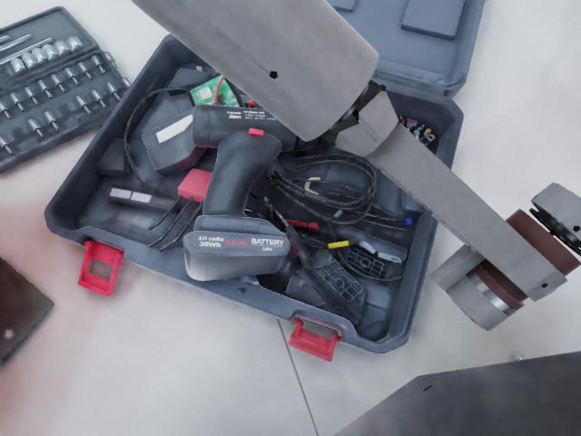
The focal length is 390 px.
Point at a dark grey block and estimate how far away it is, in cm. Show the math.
Pixel: (163, 153)
Endpoints: (167, 121), (186, 168)
Size in pixels = √((186 - 167)² + (168 - 121)²) = 51 px
Real size ≈ 6.3 cm
Depth = focal length × real size / size in pixels = 390 × 6.3 / 51 = 48.2 cm
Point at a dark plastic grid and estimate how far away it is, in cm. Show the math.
Pixel: (368, 266)
Endpoints: (343, 251), (381, 272)
Size in pixels = √((381 - 343)² + (272 - 251)²) = 43 px
Real size ≈ 4.8 cm
Depth = focal length × real size / size in pixels = 390 × 4.8 / 43 = 43.5 cm
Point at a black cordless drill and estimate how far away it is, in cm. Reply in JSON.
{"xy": [245, 141], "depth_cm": 43.3}
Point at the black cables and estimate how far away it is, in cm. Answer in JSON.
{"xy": [373, 183], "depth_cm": 46.6}
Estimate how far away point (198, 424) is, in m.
0.389
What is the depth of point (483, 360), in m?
0.409
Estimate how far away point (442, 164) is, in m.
0.196
